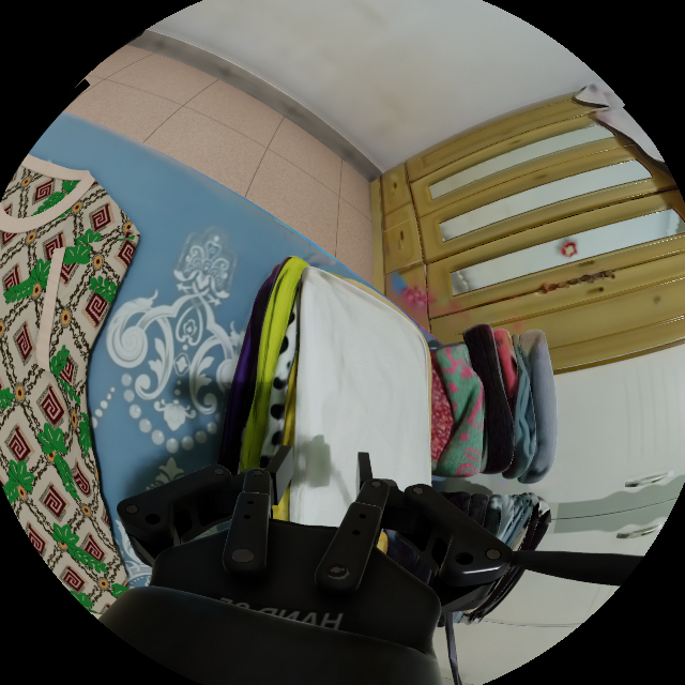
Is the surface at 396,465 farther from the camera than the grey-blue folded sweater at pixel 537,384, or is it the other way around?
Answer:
The grey-blue folded sweater at pixel 537,384.
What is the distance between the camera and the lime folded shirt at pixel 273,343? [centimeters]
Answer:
27 centimeters.
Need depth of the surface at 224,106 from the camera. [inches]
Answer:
32 inches.
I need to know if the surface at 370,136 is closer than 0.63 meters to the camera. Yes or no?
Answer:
No.
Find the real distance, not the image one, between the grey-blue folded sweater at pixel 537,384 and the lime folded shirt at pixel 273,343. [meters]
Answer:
0.54 meters.
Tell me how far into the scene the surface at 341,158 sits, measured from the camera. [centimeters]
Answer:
145 centimeters.
